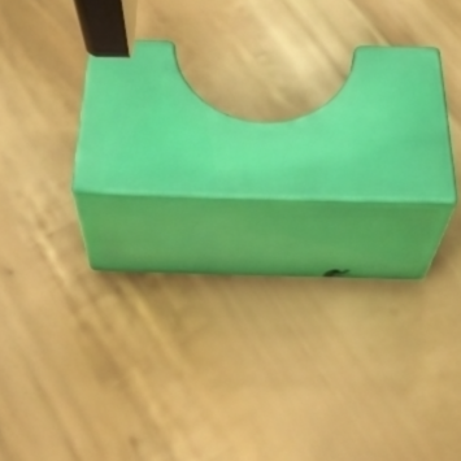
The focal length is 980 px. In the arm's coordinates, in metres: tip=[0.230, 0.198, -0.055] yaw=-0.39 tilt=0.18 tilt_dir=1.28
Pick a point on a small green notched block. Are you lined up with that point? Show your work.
Small green notched block: at (333, 168)
Where the gripper would land: (368, 146)
Gap right in the image ≈ -0.007 m
Gap up in the image ≈ -0.005 m
Image right, in the arm's axes = (cos(yaw), sin(yaw)) = (cos(-0.39), sin(-0.39)) = (0.925, -0.380)
Image up, in the arm's axes = (-sin(yaw), cos(yaw)) = (0.380, 0.925)
Move = gap right × image right + gap up × image up = -0.007 × (0.925, -0.380) + (-0.005) × (0.380, 0.925) = (-0.008, -0.002) m
Target = tip + move = (0.230, 0.198) + (-0.008, -0.002) = (0.222, 0.196) m
Distance to move = √((-0.008)² + (-0.002)²) = 0.008 m
Lined up (within 0.02 m)? 0.008 < 0.02, so yes
